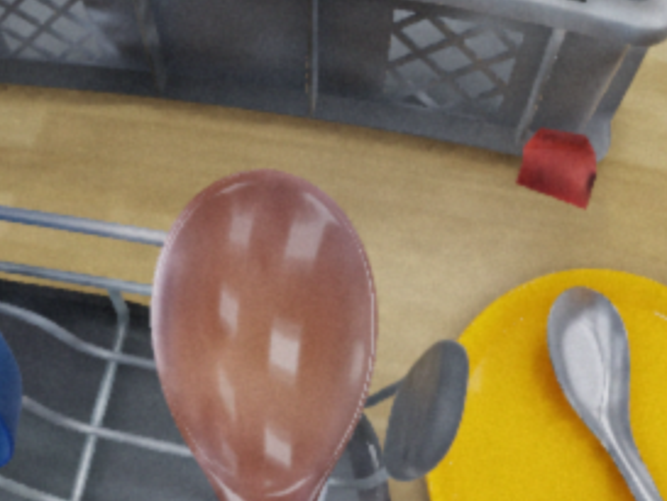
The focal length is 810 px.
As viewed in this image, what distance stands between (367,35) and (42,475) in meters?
0.24

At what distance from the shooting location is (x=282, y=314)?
0.16 metres

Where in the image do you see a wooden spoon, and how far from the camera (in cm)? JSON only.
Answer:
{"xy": [274, 428], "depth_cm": 15.3}

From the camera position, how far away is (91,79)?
0.42 meters

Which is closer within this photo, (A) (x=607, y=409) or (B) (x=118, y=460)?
(B) (x=118, y=460)

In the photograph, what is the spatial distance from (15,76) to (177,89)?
0.09 m

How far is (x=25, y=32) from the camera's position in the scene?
44.8cm

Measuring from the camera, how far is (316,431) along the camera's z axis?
152 mm

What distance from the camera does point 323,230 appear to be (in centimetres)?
16.1

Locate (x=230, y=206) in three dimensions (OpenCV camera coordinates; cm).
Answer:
(-2.0, -0.9, 15.7)

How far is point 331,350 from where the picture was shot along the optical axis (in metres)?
0.16

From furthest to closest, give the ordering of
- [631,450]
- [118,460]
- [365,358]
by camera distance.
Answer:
[631,450] > [118,460] > [365,358]

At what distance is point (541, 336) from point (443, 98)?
141 millimetres

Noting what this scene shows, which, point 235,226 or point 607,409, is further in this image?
point 607,409

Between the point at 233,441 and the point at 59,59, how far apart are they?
0.34 metres

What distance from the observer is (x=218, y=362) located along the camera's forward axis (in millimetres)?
154

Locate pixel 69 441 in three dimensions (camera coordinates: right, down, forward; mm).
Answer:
(-109, 78, 315)

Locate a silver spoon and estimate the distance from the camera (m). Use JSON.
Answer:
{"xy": [585, 375], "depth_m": 0.352}

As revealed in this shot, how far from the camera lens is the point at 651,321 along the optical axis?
1.227ft
